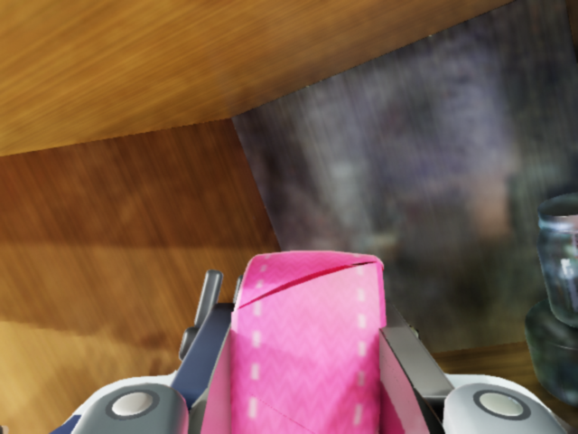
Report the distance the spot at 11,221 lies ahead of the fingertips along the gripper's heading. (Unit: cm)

10.3 cm.

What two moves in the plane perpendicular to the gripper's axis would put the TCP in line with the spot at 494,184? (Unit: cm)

20.6 cm right, 2.4 cm up.

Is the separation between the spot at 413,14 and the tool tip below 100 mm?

No.

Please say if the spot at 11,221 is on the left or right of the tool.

Left.

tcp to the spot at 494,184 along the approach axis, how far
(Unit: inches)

12.2 in.

